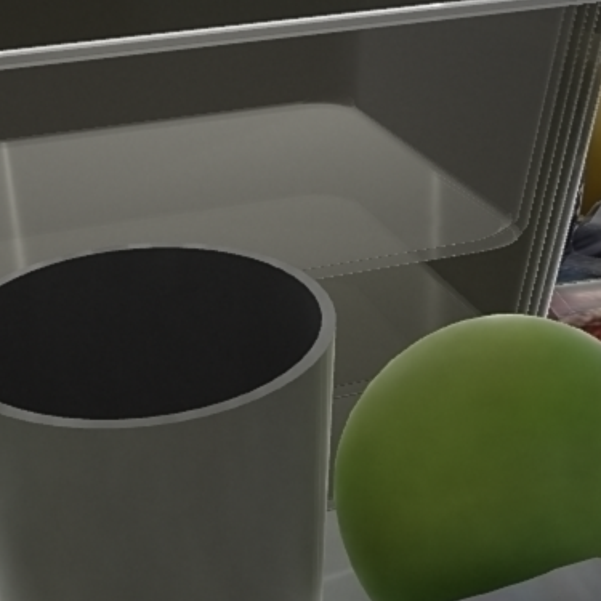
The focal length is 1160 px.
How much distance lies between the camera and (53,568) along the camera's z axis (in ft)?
0.517

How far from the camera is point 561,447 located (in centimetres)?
18.0

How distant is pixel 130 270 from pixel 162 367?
0.063 feet

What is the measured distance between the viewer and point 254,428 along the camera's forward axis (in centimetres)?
15.1

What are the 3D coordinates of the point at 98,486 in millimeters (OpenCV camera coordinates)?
(-26, 24, 148)

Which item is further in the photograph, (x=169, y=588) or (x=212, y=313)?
(x=212, y=313)

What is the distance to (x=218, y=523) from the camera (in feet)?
0.509

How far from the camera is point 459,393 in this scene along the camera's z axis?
18.7 centimetres

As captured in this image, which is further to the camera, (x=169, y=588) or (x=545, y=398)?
(x=545, y=398)

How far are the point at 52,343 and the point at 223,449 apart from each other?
55 millimetres

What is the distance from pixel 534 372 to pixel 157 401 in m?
0.065

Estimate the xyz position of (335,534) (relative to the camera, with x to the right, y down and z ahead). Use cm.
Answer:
(0.7, 4.9, 24.6)

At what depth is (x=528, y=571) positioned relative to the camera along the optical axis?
0.179 m

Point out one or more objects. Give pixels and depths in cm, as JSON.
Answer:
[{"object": "grey cylindrical container", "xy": [205, 420], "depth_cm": 14.6}]

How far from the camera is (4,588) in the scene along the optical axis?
16.9 centimetres

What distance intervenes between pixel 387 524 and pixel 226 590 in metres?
0.038

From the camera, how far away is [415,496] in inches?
7.31

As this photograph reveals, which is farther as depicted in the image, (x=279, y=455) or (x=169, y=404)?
(x=169, y=404)
